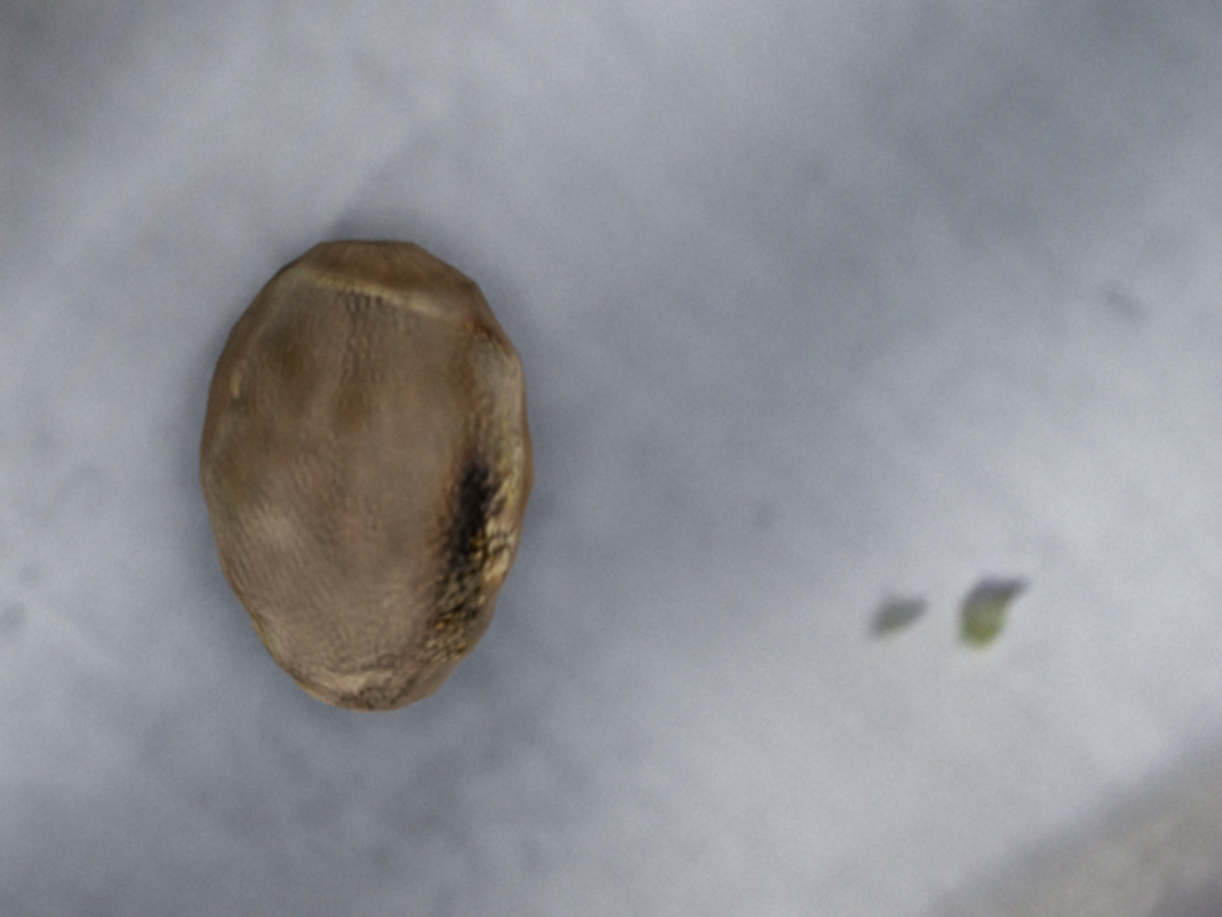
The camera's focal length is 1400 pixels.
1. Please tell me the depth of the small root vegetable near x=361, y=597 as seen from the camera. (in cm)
about 14.9 centimeters
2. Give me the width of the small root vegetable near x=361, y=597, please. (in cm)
about 3.7 centimeters
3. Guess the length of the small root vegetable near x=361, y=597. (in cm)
about 5.4 centimeters
